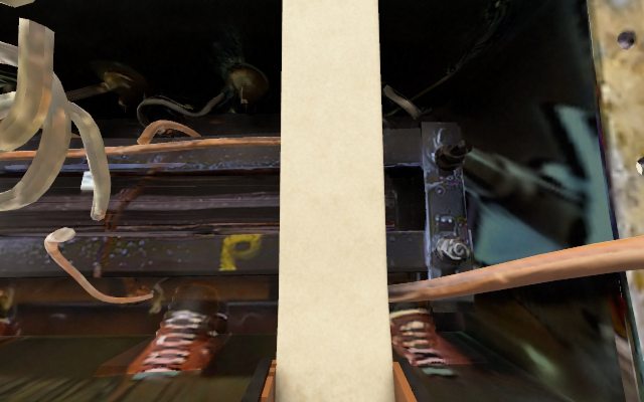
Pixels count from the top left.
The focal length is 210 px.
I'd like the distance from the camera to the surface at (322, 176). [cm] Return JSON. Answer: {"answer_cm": 9.3}
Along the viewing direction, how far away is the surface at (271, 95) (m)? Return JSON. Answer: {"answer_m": 0.250}
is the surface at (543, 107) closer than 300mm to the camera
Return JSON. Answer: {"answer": true}
